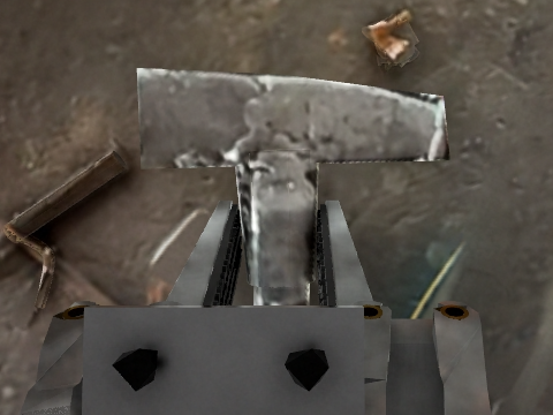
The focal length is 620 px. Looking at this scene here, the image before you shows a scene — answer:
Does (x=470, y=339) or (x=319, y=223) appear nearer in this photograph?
(x=470, y=339)

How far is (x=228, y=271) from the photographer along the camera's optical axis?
0.18m

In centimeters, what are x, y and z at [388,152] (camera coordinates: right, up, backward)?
(3.6, 1.8, -20.0)

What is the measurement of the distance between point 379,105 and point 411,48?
0.05m

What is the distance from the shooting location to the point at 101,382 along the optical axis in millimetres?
60

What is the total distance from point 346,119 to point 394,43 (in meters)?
0.06

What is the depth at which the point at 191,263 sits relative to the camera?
0.17 meters

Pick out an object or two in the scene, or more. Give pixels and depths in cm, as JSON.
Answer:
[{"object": "small crumpled scrap", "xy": [389, 45], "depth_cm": 23.8}, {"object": "steel hammer", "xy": [275, 163], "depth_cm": 19.5}]

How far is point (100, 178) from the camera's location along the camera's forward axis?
24.1 cm

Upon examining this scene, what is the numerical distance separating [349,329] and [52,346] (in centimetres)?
8.3

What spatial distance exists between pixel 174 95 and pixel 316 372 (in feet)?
0.50

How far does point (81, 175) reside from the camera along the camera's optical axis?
0.790 feet

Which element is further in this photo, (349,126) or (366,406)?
(349,126)

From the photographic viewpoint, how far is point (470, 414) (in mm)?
104

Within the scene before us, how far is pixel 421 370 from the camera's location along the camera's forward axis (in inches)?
5.20

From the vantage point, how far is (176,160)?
198 millimetres

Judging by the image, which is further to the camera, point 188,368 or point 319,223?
point 319,223

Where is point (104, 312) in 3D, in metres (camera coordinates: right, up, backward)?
(-0.017, -0.010, -0.061)
